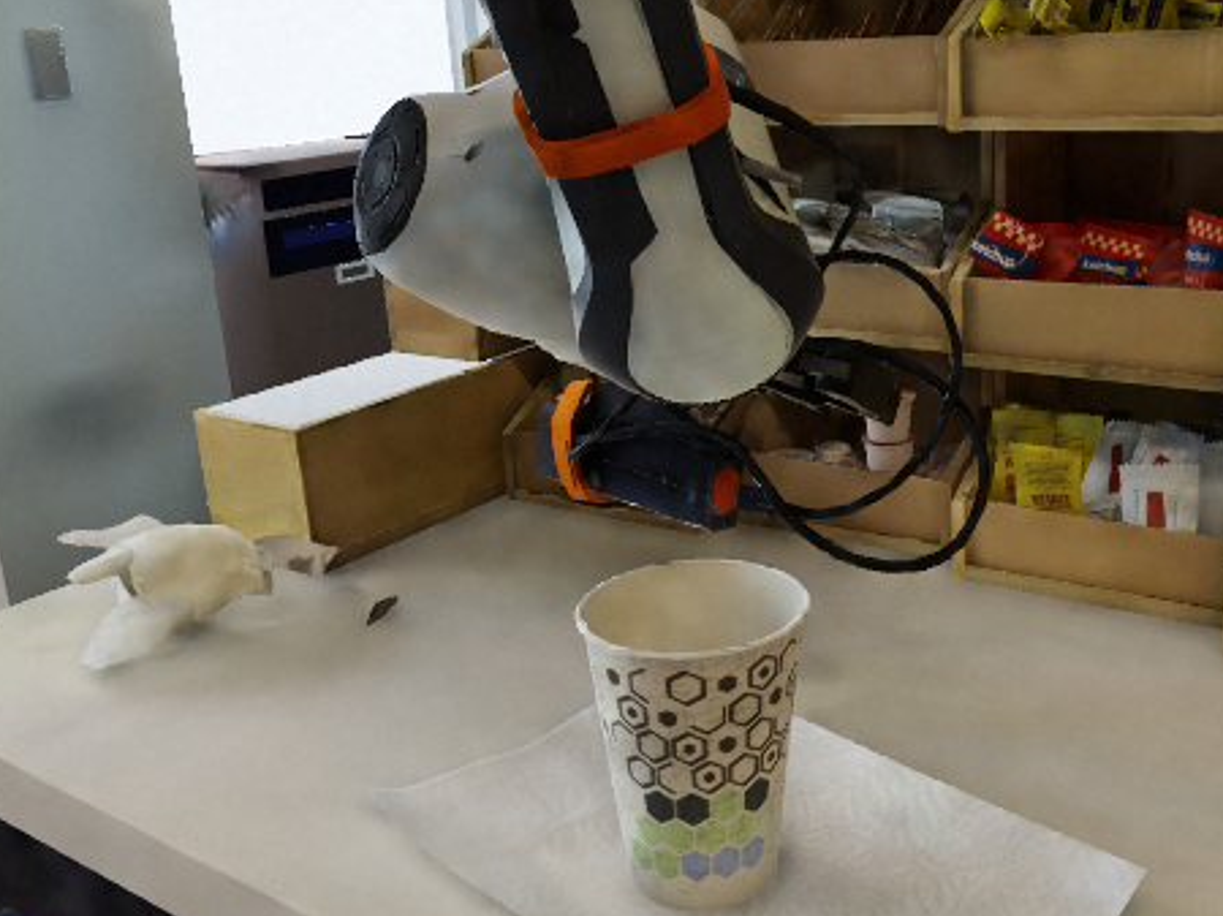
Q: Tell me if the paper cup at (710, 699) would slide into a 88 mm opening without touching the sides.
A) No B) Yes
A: B) Yes
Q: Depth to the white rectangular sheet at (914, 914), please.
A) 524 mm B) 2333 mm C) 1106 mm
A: A) 524 mm
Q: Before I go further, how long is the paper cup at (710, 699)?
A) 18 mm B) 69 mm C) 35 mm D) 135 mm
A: D) 135 mm
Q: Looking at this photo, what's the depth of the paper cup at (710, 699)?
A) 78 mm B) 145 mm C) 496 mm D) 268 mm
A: C) 496 mm
